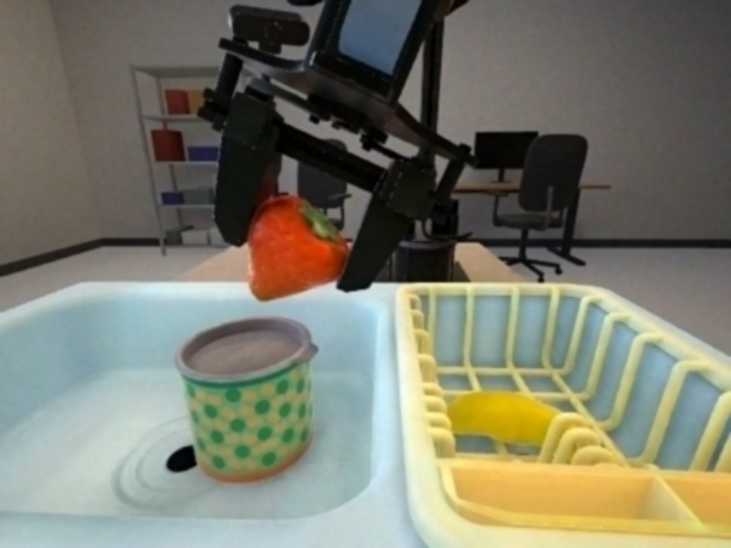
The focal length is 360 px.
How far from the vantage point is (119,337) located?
25.4 cm

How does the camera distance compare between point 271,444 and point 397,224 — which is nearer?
point 397,224

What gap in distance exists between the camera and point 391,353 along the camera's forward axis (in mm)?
168

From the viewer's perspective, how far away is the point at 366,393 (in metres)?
0.234

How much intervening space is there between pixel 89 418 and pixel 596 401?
0.978ft

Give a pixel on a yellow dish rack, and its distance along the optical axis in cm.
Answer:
[558, 511], 10.2 cm

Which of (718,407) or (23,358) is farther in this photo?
(23,358)

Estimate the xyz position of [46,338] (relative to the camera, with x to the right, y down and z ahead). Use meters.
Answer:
(-0.198, 0.040, 0.223)

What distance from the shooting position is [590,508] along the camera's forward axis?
10.1 centimetres

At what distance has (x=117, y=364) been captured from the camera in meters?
0.257

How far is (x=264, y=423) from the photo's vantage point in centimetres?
16.1

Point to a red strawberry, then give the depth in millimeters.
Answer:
(307,236), 130 millimeters

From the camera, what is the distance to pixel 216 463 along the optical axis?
0.542 ft

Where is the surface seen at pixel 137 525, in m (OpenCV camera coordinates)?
(-0.056, 0.062, 0.088)

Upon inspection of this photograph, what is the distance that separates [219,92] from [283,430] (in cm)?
14.4

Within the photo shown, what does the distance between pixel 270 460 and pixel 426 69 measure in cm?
40.9

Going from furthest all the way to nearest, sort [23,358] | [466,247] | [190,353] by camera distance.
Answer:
[466,247] → [23,358] → [190,353]

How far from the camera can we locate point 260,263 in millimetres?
140

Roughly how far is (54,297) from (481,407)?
0.908ft
